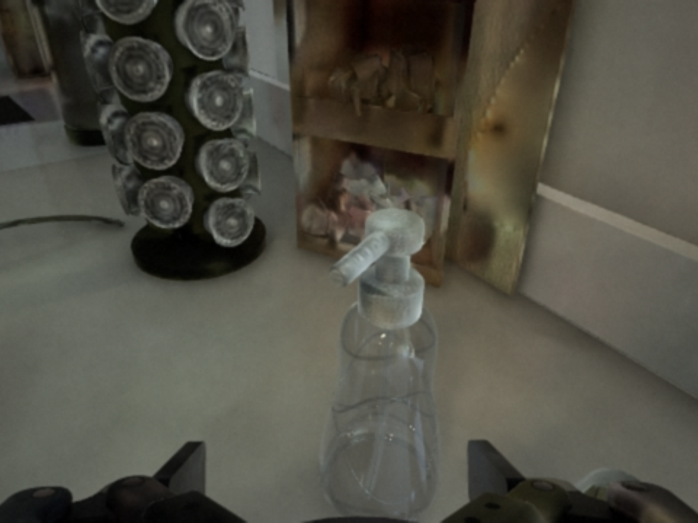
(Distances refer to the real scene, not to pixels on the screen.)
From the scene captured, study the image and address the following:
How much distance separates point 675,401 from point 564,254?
13.6 centimetres

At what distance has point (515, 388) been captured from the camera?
403 mm

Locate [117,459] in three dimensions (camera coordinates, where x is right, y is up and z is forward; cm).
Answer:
(-15.4, -13.1, 34.1)

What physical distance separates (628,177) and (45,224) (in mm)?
620

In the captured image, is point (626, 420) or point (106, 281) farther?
point (106, 281)

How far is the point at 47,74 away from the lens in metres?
1.30

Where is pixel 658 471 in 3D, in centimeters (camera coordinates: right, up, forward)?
(19.7, -13.4, 34.3)

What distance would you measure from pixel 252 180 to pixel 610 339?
1.173 ft

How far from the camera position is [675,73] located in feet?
1.19

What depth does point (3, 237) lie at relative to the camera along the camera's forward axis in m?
0.59

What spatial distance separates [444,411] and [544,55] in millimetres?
276

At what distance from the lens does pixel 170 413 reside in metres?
0.38

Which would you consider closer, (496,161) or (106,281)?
(496,161)

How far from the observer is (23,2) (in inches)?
48.92

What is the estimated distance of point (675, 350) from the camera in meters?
0.40

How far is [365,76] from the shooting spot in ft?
1.52
